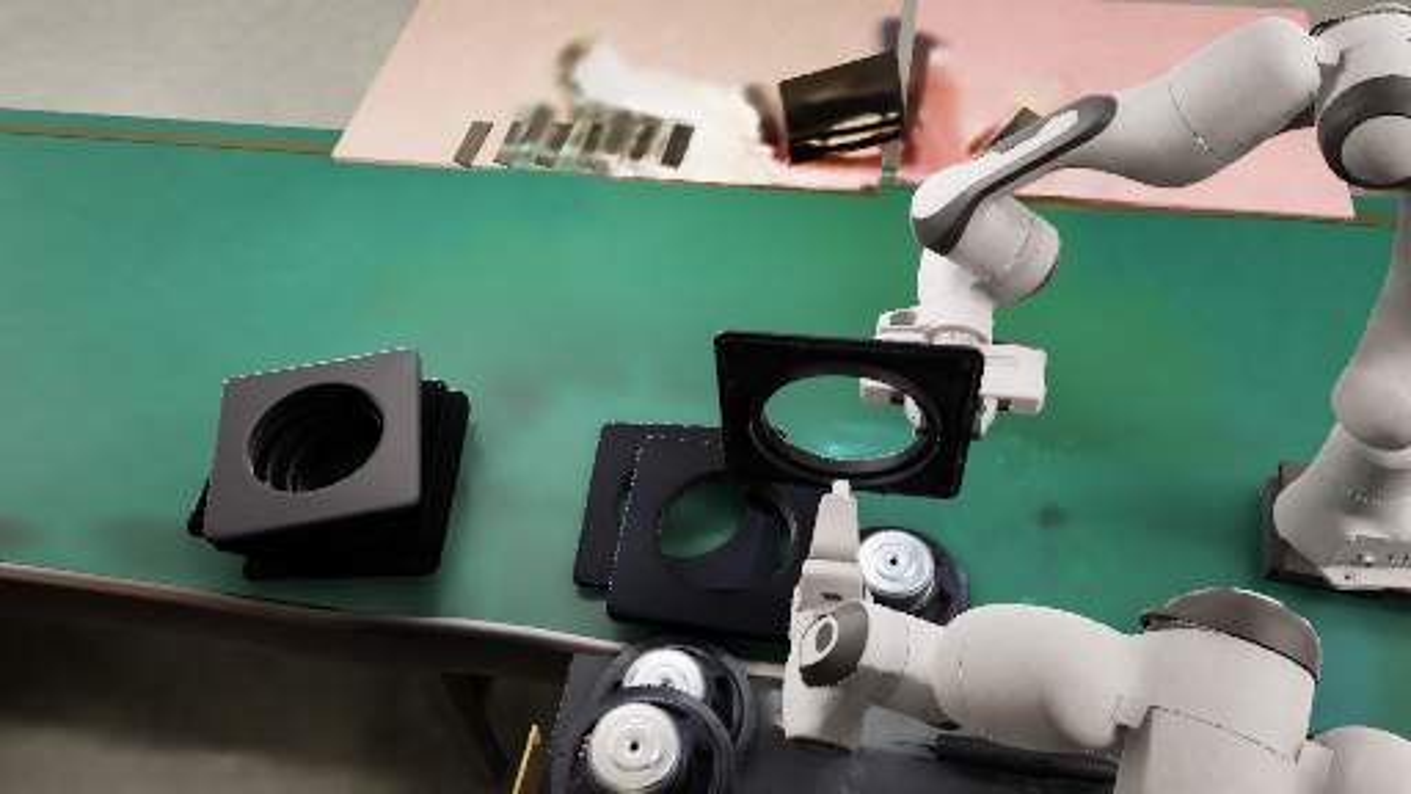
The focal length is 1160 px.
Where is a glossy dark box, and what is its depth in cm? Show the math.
Location: (847, 111)
Opposite edges: (780, 123), (900, 93)
Span in the image = sqrt((900 - 780)^2 + (123 - 93)^2) = 124 px
Real span ≈ 22.8 cm
Distance from the camera = focal length * real span / span in the image = 1160 * 22.8 / 124 = 213.3 cm
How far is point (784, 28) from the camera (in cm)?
234.6
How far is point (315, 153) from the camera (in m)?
2.204
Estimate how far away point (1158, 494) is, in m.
1.604
